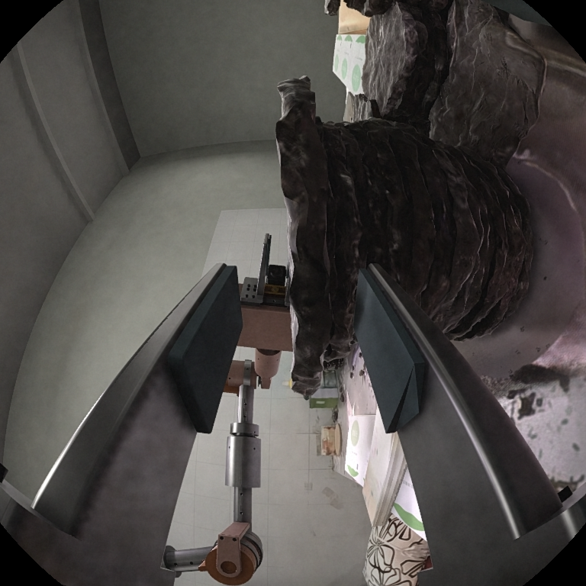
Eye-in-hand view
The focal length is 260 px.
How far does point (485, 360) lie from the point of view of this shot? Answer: 8 inches
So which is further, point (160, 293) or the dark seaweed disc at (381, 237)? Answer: Point (160, 293)
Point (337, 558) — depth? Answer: 32 inches
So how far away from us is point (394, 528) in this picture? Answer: 21 inches
